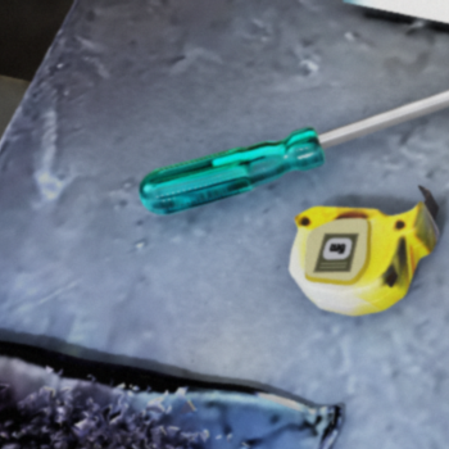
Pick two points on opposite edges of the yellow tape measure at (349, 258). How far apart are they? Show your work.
Physical size ≈ 7.1 cm
Endpoints: (290, 271), (437, 240)
Size in the image = sqrt((437 - 290)^2 + (271 - 240)^2) = 150 px
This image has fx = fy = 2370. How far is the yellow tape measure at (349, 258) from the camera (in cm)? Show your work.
Depth = focal length * physical size / size in the image = 2370 * 7.1 / 150 = 112.2 cm
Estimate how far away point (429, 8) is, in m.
1.186
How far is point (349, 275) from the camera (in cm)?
110.0
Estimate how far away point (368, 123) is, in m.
1.159
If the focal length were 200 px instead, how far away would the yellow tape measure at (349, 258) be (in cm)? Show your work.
Depth = focal length * physical size / size in the image = 200 * 7.1 / 150 = 9.5 cm
